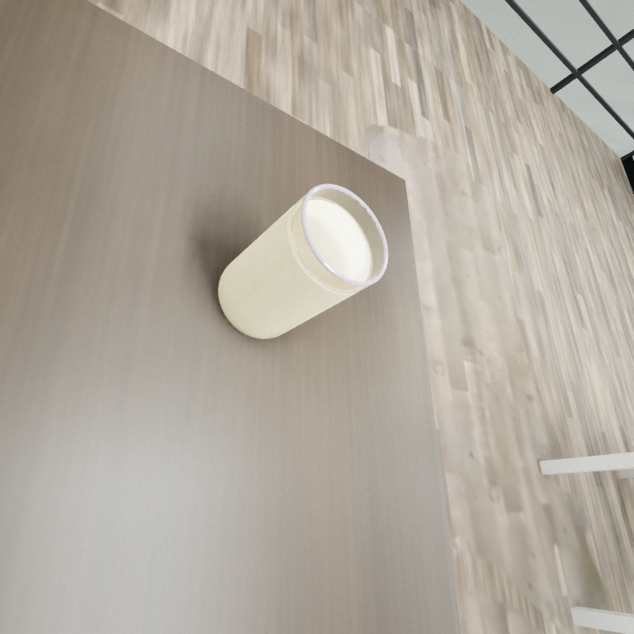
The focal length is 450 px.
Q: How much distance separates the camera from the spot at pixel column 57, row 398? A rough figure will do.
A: Estimated at 7 inches.
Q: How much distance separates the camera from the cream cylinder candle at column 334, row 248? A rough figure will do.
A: Estimated at 8 inches.
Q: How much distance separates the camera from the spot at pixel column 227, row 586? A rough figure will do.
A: Estimated at 8 inches.
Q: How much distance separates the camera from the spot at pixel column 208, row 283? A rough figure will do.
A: Estimated at 10 inches.
